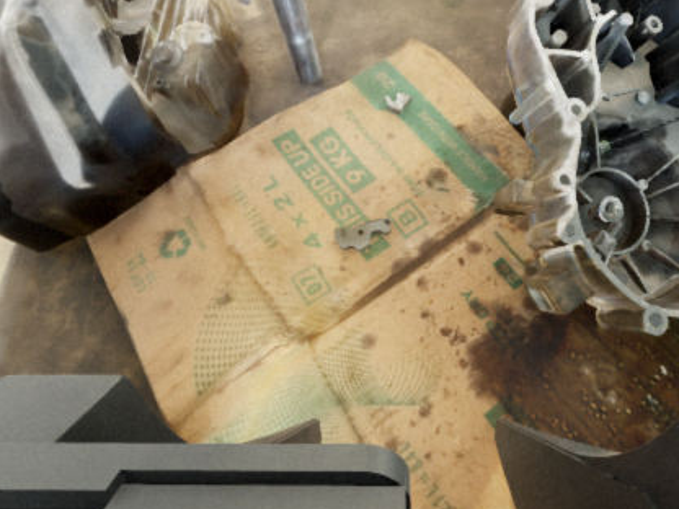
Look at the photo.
Q1. How far does the hand need to go straight ahead to be even with the bulky black cover at (2,105)? Report lengths in cm.
A1. 22.2

Q2. How far does the hand need to go straight ahead to be even with the metal engine crankcase at (639,119)? Report lengths in cm.
A2. 30.2

Q3. How far does the hand need to go straight ahead to be even with the small grey metal bracket at (376,227)? Report lengths in cm.
A3. 26.0

